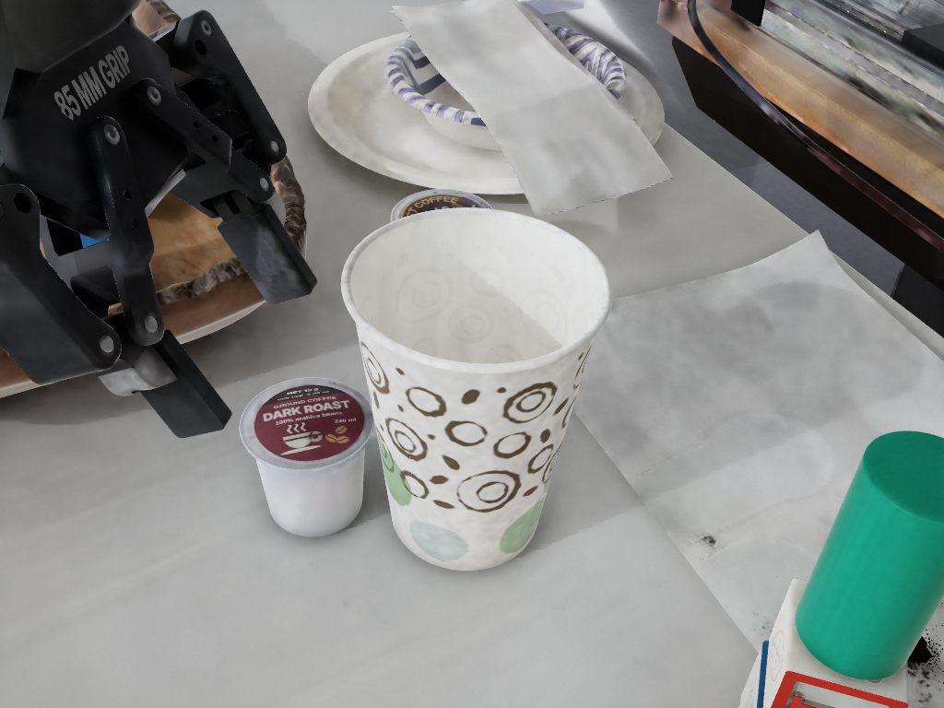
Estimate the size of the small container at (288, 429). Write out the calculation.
Real size ≈ 6.1 cm
Edges: (288, 379), (347, 525)
Size in the image = √((347 − 288)² + (525 − 379)²) = 157 px
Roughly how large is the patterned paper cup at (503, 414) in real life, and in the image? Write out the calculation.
Real size ≈ 12.6 cm
Edges: (458, 208), (531, 538)
Size in the image = √((531 − 458)² + (538 − 208)²) = 338 px
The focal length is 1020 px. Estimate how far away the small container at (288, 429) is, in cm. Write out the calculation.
Depth = focal length × real size ÷ size in the image = 1020 × 6.1 ÷ 157 = 39.6 cm
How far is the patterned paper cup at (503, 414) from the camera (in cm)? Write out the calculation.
Depth = focal length × real size ÷ size in the image = 1020 × 12.6 ÷ 338 = 38.0 cm
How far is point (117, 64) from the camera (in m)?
0.320
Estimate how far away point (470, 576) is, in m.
0.383
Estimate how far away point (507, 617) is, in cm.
36.9
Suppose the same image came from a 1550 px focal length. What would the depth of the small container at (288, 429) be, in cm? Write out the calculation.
Depth = focal length × real size ÷ size in the image = 1550 × 6.1 ÷ 157 = 60.2 cm
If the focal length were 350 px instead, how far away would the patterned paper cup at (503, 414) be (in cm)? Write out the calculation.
Depth = focal length × real size ÷ size in the image = 350 × 12.6 ÷ 338 = 13.0 cm
